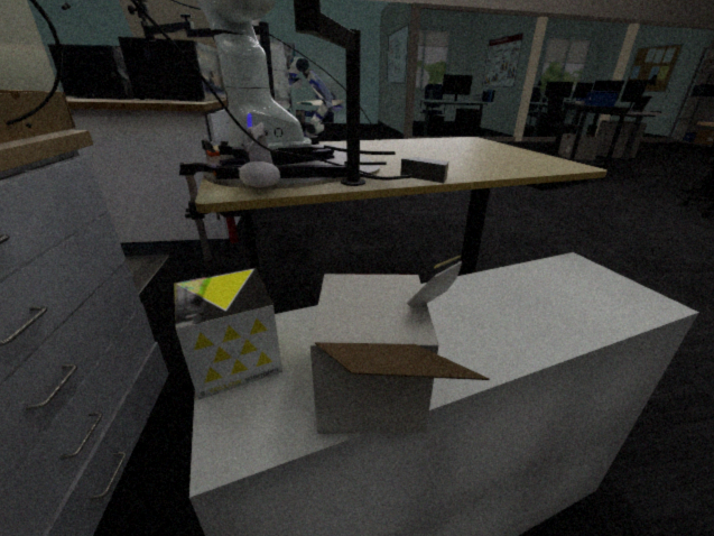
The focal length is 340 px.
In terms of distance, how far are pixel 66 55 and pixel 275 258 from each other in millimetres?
1486

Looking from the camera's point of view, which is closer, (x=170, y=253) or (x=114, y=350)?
(x=114, y=350)

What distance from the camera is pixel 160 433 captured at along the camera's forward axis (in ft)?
3.68

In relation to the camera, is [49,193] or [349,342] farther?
[49,193]

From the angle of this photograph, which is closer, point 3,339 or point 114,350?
point 3,339

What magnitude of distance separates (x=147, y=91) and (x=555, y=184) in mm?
2125

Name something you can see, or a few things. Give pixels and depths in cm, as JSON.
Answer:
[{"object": "carton", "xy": [354, 335], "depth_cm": 36.6}, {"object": "box", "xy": [235, 303], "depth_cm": 45.9}]

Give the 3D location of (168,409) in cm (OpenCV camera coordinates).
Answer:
(-63.2, 48.1, 120.1)

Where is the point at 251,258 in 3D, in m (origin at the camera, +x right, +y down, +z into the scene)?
(-0.367, -0.033, 1.235)

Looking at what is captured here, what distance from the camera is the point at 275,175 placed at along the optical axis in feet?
2.40

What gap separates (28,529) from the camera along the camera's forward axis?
0.63 m

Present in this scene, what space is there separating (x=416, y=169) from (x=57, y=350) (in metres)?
0.86

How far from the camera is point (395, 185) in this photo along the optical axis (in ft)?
2.63

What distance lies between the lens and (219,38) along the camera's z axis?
32.67 inches

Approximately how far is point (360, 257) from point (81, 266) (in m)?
1.56

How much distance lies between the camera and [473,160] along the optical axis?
105.6cm

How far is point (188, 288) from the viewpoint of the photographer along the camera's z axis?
492 mm

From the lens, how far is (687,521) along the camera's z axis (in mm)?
844
